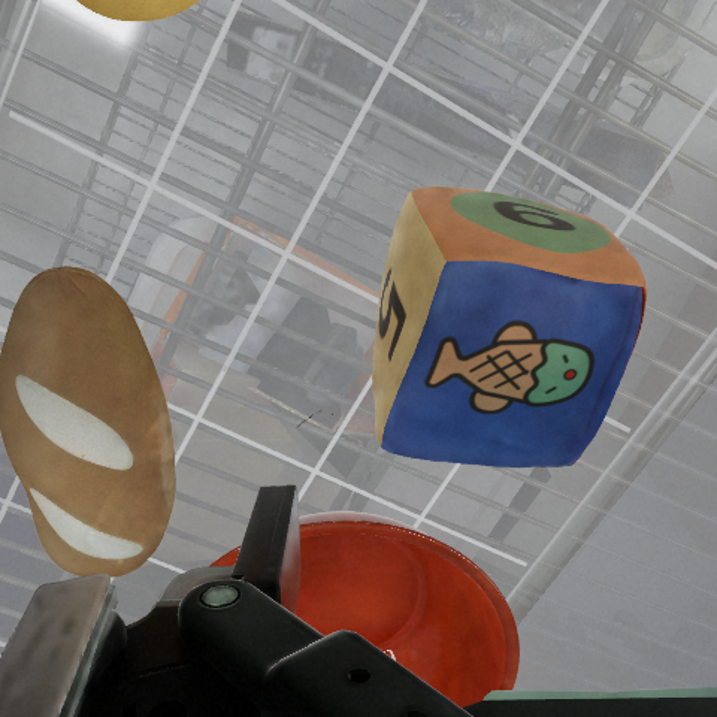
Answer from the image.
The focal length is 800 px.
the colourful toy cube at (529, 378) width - 9.3 centimetres.
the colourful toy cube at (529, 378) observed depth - 26.6 centimetres.
